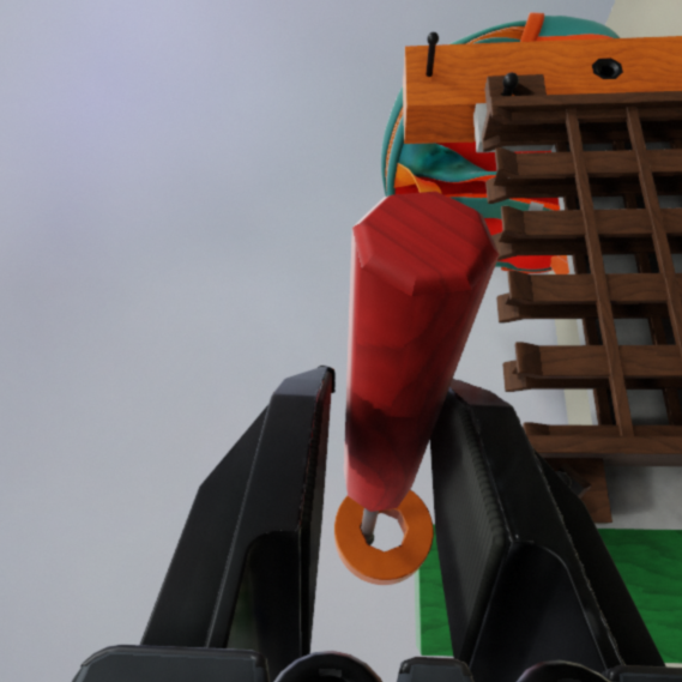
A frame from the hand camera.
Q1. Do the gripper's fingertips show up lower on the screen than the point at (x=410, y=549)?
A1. Nope.

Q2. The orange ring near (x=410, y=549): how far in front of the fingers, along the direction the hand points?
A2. Looks like 15 millimeters.

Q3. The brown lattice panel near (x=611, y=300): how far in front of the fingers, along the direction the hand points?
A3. Looks like 125 millimeters.

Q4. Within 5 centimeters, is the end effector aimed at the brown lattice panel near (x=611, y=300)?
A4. nope

